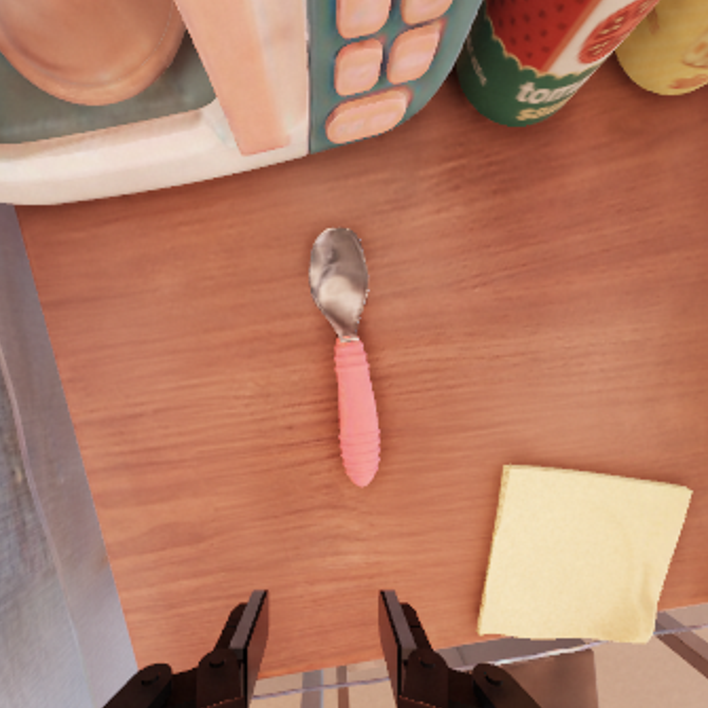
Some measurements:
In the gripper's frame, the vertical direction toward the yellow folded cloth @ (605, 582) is down.
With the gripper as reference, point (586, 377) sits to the right.
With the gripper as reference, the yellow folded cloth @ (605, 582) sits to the right.
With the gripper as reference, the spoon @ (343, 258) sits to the right.
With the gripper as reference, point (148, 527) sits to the left.
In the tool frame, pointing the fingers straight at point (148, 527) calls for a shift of 103 mm left and 22 mm up.
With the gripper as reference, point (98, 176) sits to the left.
